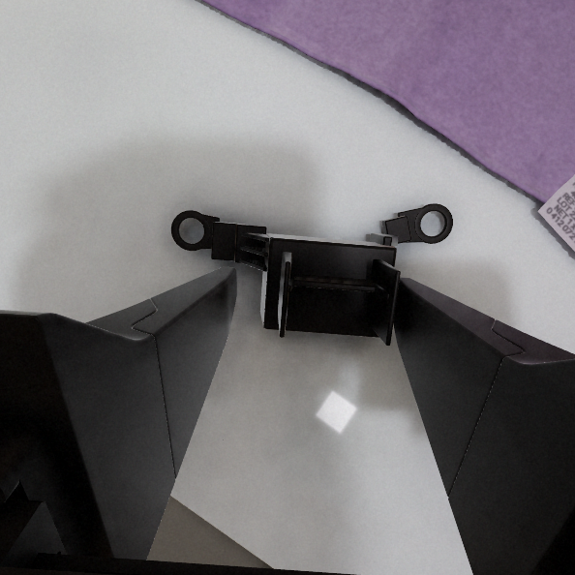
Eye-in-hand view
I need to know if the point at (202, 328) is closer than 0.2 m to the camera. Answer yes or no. Yes
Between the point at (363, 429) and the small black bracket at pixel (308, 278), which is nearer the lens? I'd say the small black bracket at pixel (308, 278).
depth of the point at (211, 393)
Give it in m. It's roughly 0.140 m from the lens.
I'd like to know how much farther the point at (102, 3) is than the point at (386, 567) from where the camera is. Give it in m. Depth difference is 0.021 m.
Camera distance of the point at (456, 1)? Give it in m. 0.150 m or so.
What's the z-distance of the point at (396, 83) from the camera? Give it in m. The depth is 0.145 m.
